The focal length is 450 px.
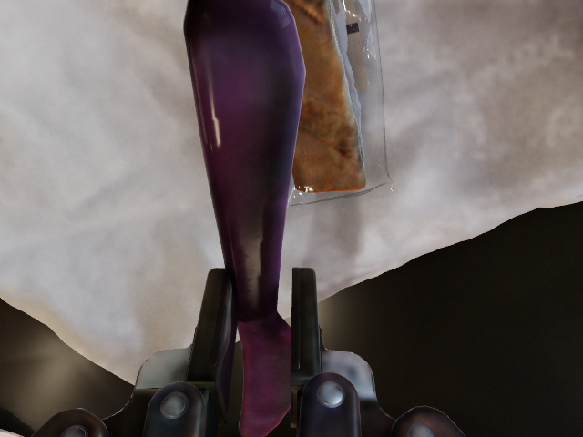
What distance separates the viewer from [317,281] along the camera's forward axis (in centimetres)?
19.5

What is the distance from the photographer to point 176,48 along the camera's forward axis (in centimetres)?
15.9

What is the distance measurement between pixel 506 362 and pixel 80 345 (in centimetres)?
24.6

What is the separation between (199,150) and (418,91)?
88mm

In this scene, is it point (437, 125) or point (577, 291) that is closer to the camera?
point (437, 125)

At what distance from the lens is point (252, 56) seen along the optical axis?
0.086 m

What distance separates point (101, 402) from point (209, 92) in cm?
30.1

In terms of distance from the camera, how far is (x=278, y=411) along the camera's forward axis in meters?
0.178

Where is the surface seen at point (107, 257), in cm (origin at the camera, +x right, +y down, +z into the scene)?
(-8.7, 1.8, 21.1)

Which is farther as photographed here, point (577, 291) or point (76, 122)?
point (577, 291)

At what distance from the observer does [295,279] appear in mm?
123

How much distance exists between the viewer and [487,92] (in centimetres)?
16.1

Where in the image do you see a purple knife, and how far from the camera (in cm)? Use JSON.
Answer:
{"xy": [242, 172], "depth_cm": 10.0}

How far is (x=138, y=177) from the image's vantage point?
0.192 meters

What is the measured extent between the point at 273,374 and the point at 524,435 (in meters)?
0.263

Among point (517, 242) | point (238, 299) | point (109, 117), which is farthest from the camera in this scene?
point (517, 242)

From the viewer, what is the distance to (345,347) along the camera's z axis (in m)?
0.272

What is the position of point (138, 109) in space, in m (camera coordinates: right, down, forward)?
(-0.060, -0.043, 0.175)
